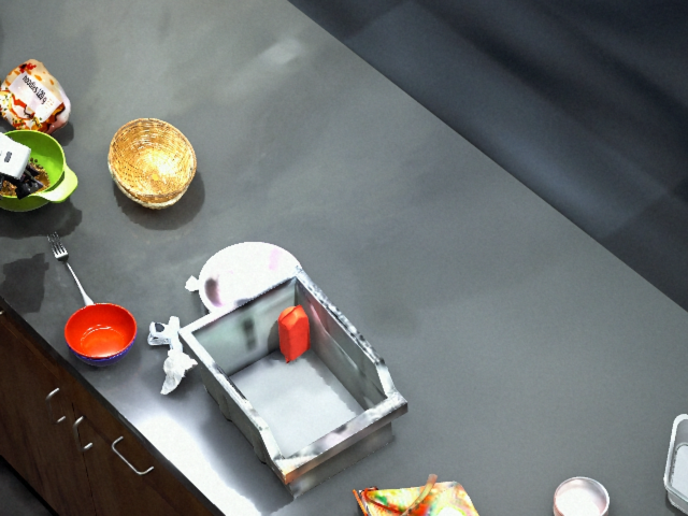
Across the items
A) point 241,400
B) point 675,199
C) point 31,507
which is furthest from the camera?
point 675,199

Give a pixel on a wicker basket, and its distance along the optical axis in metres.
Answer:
[157, 171], 4.741 metres

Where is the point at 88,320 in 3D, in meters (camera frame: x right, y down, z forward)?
(-0.499, 0.123, 4.477)

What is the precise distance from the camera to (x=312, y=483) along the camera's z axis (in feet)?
13.833

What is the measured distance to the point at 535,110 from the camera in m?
6.092

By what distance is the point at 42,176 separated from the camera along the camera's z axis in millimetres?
4734

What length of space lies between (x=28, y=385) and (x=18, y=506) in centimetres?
60.9

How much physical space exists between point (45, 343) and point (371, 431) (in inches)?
28.34

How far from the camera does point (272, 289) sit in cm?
431.9

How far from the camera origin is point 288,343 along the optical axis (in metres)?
4.357

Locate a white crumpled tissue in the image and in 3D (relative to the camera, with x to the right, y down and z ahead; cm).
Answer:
(172,369), at (-32.8, 21.3, 437.6)

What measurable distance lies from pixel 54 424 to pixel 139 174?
21.39 inches

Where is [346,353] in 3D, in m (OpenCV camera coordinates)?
(0.005, 0.178, 4.286)

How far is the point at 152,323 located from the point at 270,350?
236 mm

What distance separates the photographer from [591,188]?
590.4cm

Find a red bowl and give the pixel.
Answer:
(91, 325)

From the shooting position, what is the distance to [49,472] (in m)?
5.052

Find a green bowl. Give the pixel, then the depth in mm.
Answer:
[57, 168], 4728 mm

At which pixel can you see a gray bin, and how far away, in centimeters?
(343, 402), 434.7 centimeters

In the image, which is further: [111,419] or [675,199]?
[675,199]

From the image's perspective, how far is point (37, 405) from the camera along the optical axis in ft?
15.905
